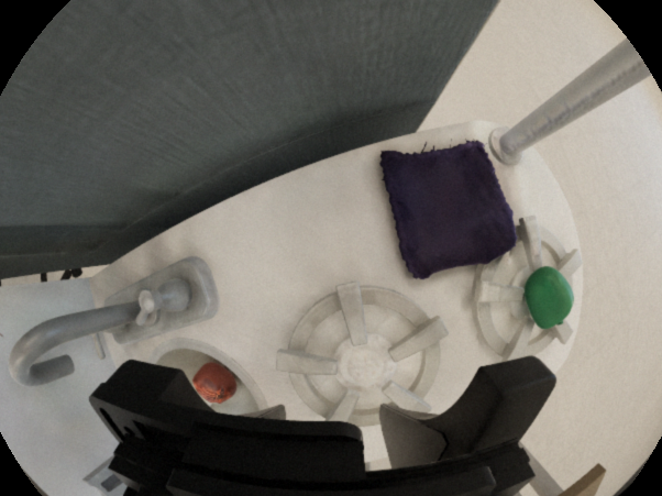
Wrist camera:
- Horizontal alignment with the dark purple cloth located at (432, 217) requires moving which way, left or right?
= right
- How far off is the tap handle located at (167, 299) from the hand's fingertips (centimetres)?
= 14.6
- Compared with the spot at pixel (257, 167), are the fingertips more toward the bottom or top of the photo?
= bottom
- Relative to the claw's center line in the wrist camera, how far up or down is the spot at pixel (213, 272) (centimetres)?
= 5.8 up
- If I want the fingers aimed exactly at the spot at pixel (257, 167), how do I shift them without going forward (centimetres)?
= 9.4 to the left, 15.4 up
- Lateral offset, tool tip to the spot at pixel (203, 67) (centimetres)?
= 7.6 to the left
